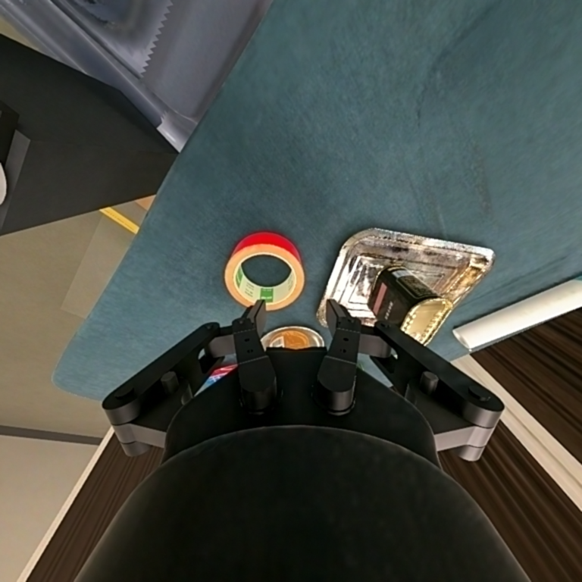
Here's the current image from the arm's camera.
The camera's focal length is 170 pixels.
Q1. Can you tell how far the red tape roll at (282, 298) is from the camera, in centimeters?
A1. about 24.9 cm

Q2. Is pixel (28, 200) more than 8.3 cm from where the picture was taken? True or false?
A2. true

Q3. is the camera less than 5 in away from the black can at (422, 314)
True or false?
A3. false

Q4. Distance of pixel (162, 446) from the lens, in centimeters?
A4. about 6.0 cm

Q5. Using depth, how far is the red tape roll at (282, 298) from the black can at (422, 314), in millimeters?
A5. about 183 mm

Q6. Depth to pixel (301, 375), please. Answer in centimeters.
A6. about 7.0 cm

